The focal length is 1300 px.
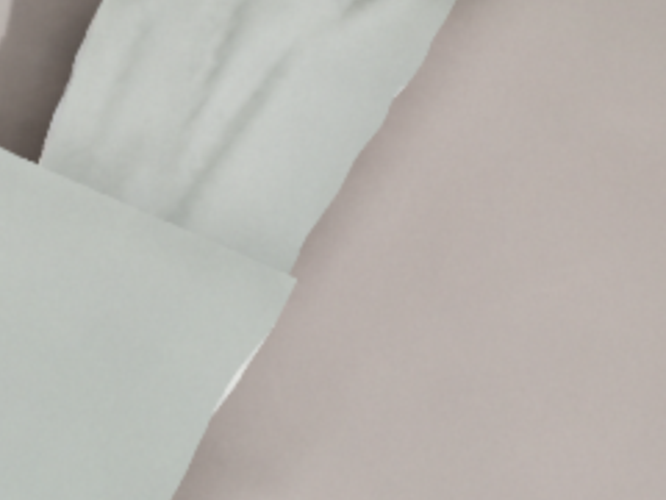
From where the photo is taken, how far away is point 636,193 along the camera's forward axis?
18.1 centimetres

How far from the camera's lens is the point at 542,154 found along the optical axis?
0.18 metres

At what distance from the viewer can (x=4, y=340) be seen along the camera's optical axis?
0.11m

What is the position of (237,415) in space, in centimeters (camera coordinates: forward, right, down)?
(14.3, -1.1, 1.8)

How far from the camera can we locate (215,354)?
0.12 m

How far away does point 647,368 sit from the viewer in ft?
0.55

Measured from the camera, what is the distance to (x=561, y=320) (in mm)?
165

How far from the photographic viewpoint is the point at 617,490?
15.5 cm

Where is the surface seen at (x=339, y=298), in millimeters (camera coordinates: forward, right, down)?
(156, 1, 6)

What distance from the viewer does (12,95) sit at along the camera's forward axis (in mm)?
154

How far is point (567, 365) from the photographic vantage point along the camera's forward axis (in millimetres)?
162
